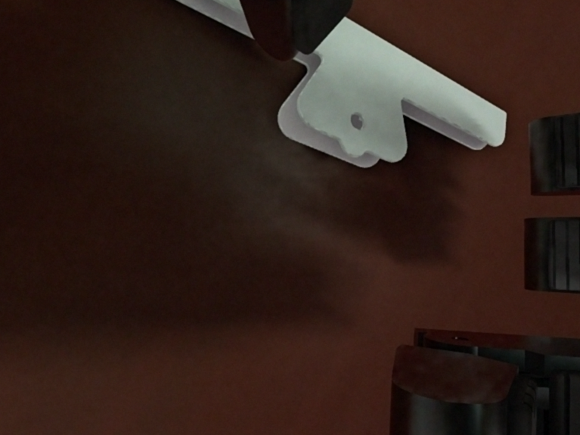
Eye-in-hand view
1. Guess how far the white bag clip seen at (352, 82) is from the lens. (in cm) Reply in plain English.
From where the picture was taken, the white bag clip seen at (352, 82) is about 14.1 cm away.
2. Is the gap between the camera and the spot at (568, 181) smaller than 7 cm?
No
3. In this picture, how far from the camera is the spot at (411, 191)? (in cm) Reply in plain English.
The spot at (411, 191) has a depth from the camera of 17.2 cm.
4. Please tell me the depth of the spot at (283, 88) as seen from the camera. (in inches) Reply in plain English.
The spot at (283, 88) sits 5.8 in from the camera.
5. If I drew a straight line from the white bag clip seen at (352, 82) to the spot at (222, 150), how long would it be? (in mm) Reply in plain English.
The estimated distance from the spot at (222, 150) to the white bag clip seen at (352, 82) is 50 mm.
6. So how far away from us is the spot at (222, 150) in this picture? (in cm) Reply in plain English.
From where the picture was taken, the spot at (222, 150) is about 14.2 cm away.
